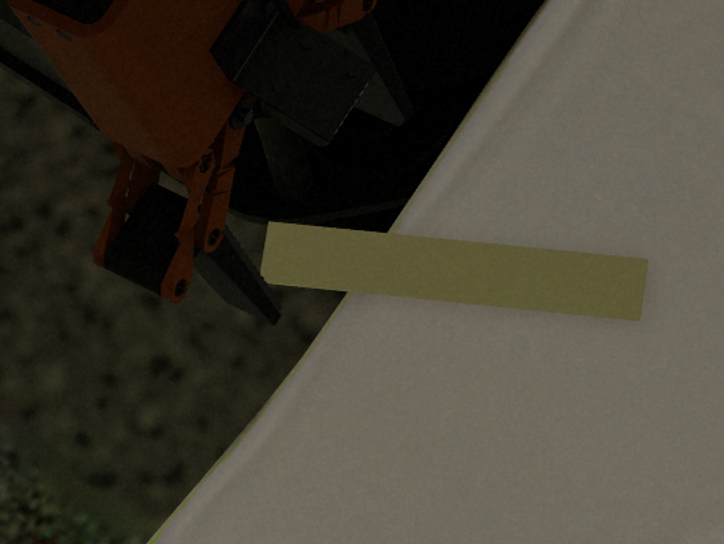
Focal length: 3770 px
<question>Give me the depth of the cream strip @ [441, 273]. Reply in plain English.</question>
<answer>It's about 1.43 metres away.</answer>
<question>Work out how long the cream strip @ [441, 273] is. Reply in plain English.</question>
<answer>It's 0.15 metres long.</answer>
